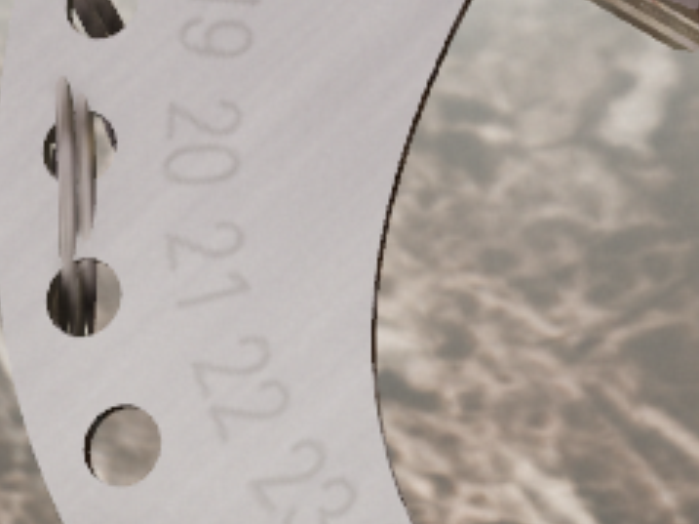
As for point (463, 288) and the keyring seen at (264, 311), the farther away is point (463, 288).
Between point (545, 341) and point (296, 253), the one that comes first in depth is point (296, 253).
The distance from the camera to point (130, 218) comes out to 4 inches.
Of point (138, 332) and point (507, 86), the one sitting further away is point (507, 86).
